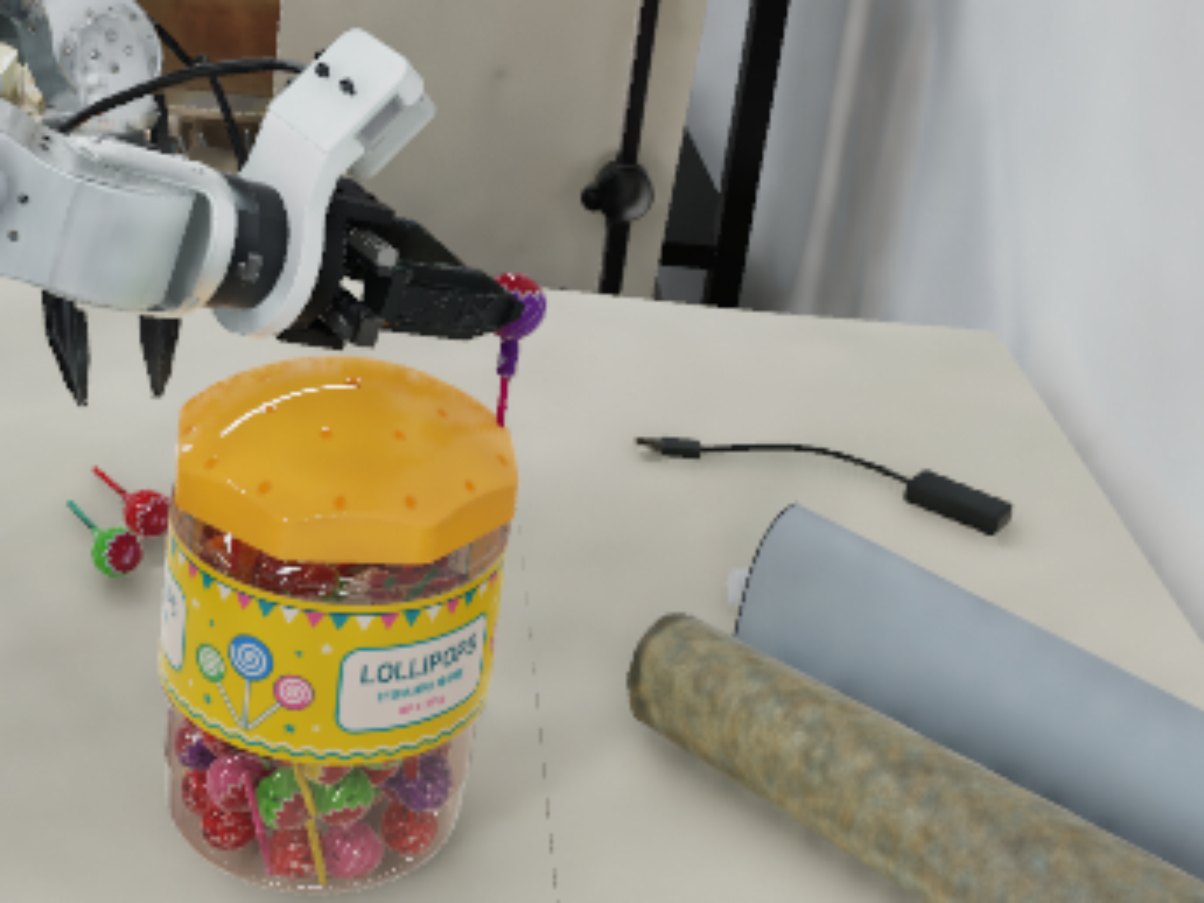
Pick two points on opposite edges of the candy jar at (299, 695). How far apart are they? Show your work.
Actual span ≈ 13.6 cm
Opposite edges: (161, 680), (478, 716)
Span in the image = √((478 - 161)² + (716 - 680)²) = 319 px
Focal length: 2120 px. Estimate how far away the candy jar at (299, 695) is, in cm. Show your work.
Distance = focal length · actual span / span in the image = 2120 · 13.6 / 319 = 90.4 cm
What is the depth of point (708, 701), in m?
1.030
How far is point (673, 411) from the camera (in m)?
1.432
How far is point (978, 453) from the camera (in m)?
1.442
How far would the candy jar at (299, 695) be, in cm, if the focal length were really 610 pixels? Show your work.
Distance = focal length · actual span / span in the image = 610 · 13.6 / 319 = 26.0 cm
